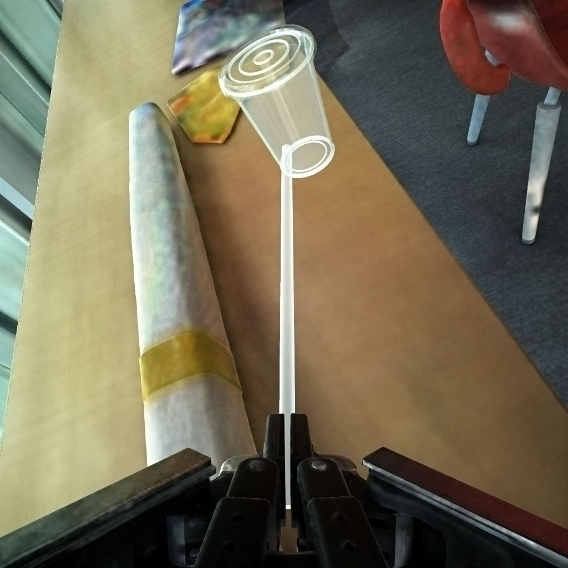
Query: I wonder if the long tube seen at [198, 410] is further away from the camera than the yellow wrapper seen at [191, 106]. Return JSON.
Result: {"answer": false}
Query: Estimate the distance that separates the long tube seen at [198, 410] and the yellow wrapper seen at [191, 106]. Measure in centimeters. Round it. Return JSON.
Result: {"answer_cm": 49}
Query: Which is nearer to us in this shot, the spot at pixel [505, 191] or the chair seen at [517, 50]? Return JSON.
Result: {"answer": "chair seen at [517, 50]"}
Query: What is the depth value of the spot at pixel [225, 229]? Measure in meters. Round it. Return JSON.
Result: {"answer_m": 0.49}
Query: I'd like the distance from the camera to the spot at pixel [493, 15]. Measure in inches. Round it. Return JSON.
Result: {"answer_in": 30}
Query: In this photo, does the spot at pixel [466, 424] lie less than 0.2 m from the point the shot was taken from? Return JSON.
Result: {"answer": false}
